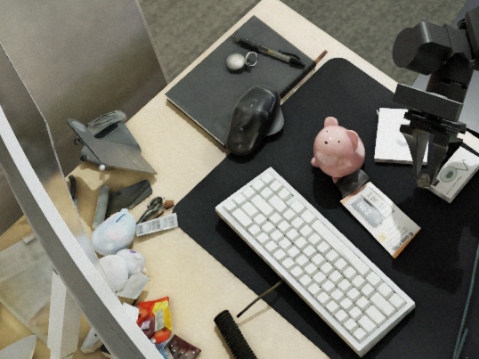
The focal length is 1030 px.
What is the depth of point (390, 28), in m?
2.690
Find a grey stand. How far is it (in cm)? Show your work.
Pixel: (97, 136)
Endpoints: (85, 161), (132, 135)
Size in pixels = sqrt((132 - 85)^2 + (161 - 135)^2) = 54 px
Real size: about 8.7 cm
Depth = focal length * real size / size in pixels = 1030 * 8.7 / 54 = 165.9 cm
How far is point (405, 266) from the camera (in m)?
1.547
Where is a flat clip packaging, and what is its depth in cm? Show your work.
Pixel: (383, 220)
Endpoints: (341, 177), (407, 243)
Size in pixels = sqrt((407 - 341)^2 + (243 - 177)^2) = 93 px
Real size: about 14.5 cm
Depth = focal length * real size / size in pixels = 1030 * 14.5 / 93 = 160.6 cm
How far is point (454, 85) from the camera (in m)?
1.442
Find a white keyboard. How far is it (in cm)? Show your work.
Pixel: (323, 269)
Endpoints: (244, 186), (389, 331)
Size in pixels = sqrt((389 - 244)^2 + (331 - 186)^2) = 205 px
Real size: about 32.1 cm
Depth = focal length * real size / size in pixels = 1030 * 32.1 / 205 = 161.3 cm
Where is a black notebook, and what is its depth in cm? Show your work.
Pixel: (208, 97)
Endpoints: (194, 122), (285, 39)
Size in pixels = sqrt((285 - 194)^2 + (122 - 39)^2) = 123 px
Real size: about 21.6 cm
Depth = focal length * real size / size in pixels = 1030 * 21.6 / 123 = 180.9 cm
